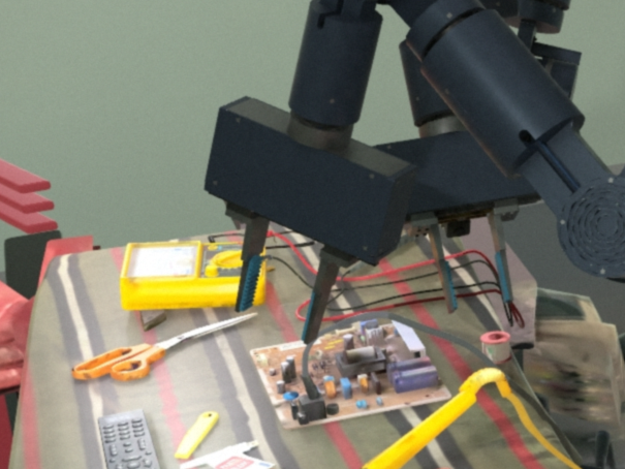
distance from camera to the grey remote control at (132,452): 155 cm.
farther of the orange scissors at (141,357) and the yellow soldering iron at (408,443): The orange scissors.
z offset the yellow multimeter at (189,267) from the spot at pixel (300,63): 57 cm.
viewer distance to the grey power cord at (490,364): 154 cm.
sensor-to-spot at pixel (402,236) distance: 201 cm.
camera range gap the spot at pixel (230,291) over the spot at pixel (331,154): 54 cm.
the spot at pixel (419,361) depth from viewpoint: 165 cm.
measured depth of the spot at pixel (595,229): 125 cm.
